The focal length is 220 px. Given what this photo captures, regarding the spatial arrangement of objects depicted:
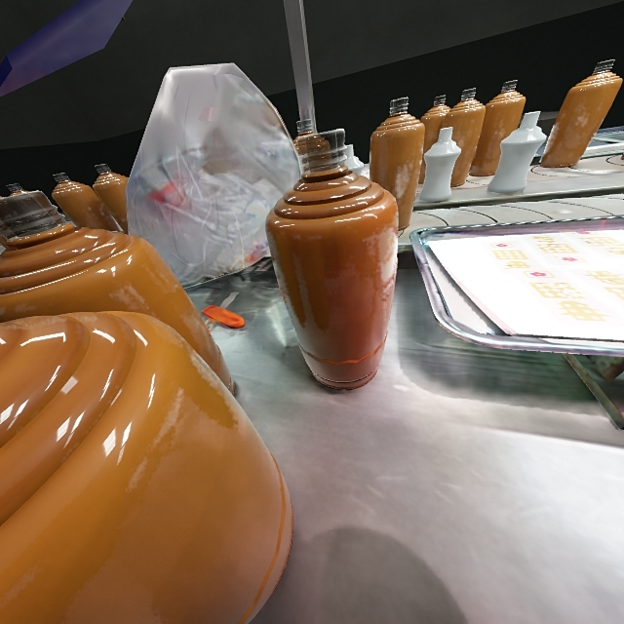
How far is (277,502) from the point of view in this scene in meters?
0.101

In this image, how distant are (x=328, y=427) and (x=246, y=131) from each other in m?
0.366

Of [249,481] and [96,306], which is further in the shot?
[96,306]

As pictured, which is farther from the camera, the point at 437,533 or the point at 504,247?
the point at 504,247

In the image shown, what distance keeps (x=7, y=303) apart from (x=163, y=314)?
5.7 cm

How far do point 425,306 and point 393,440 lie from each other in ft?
0.570

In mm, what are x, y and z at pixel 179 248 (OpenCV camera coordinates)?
(-220, -106, 364)

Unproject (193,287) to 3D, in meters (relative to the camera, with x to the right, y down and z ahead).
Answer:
(-0.229, -0.048, 0.423)

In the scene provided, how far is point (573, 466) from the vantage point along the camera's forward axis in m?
0.143

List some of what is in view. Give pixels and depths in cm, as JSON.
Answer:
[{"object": "orange-brown bottle", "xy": [337, 299], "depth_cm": 13.0}, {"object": "printed label sheet", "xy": [542, 290], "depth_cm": 19.8}, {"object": "white bottle", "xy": [441, 171], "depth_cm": 47.1}]

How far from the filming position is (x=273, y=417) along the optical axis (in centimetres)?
20.0

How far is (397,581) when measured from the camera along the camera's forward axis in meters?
0.119

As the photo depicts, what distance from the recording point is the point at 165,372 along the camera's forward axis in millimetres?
51

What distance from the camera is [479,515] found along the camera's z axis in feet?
0.437

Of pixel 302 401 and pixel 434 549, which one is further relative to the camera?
pixel 302 401

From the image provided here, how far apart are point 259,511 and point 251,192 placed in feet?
1.023

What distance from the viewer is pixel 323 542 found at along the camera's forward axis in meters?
0.135

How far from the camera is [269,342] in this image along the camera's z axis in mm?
275
